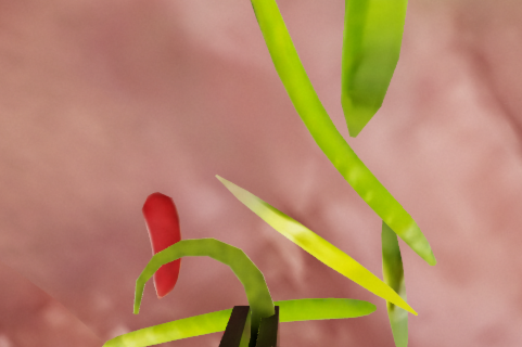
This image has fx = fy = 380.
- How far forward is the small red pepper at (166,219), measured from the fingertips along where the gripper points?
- Approximately 4.5 cm.
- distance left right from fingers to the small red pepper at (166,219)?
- Looks like 5.2 cm to the left.
